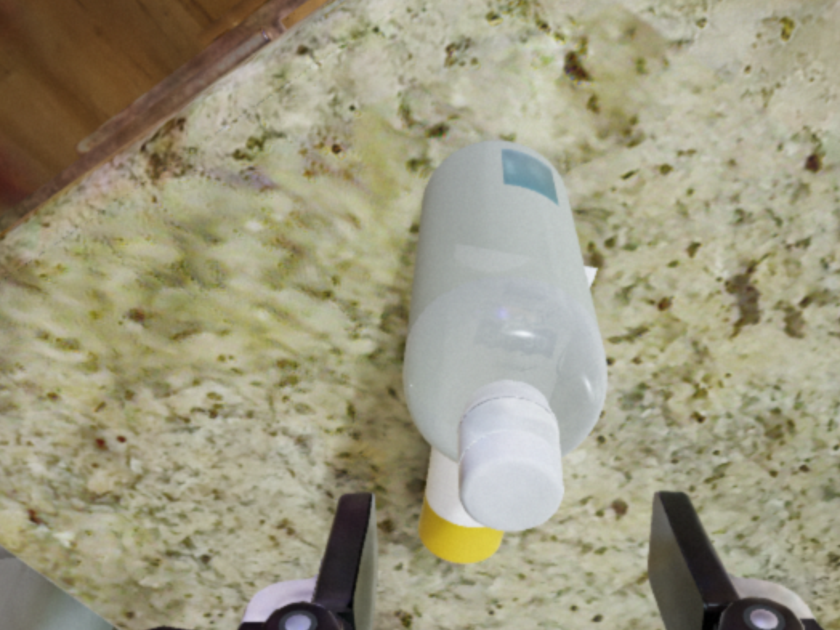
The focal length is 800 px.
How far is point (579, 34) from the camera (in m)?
0.286
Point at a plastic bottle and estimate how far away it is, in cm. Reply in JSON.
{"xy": [488, 202], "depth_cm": 25.8}
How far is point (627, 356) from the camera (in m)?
0.366
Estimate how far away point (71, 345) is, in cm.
36.5
